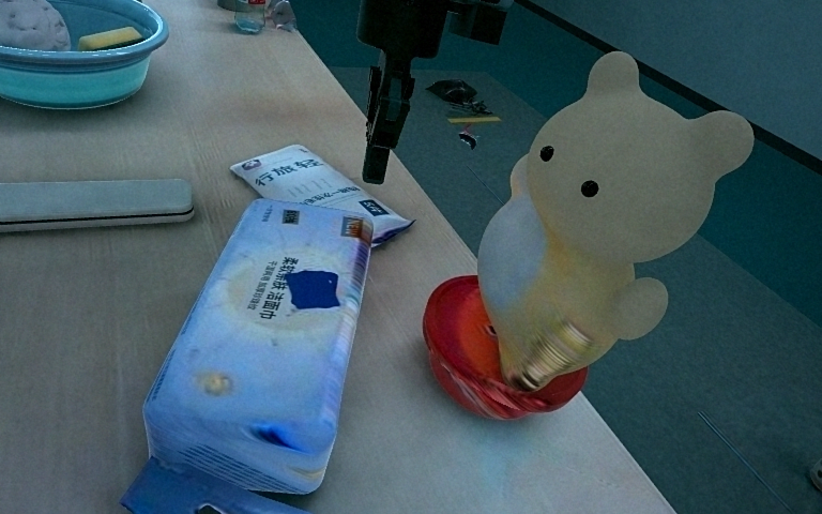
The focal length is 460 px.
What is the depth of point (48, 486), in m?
0.252
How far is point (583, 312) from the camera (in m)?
0.253
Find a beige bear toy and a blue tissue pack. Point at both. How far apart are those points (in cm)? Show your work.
Beige bear toy: pixel (563, 304), depth ≈ 25.5 cm
Blue tissue pack: pixel (287, 285), depth ≈ 28.9 cm
Difference across the image ≈ 16.2 cm
Depth difference = 28.9 - 25.5 = 3.4 cm
Total distance = √(difference across the image² + depth difference²) = √(16.2² + 3.4²) = 16.6 cm
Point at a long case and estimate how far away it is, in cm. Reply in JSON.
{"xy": [49, 213], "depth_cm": 37.2}
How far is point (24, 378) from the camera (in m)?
0.291
